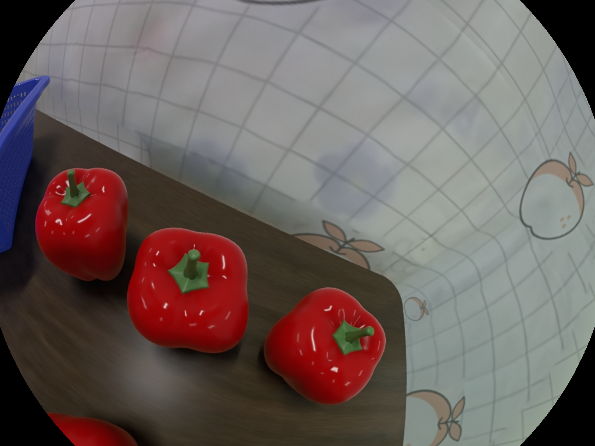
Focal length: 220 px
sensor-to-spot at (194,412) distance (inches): 4.3
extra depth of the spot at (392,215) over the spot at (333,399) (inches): 8.8
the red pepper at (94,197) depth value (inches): 3.7
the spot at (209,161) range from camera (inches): 11.9
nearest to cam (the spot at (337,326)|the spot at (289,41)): spot at (337,326)
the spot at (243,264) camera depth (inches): 4.9
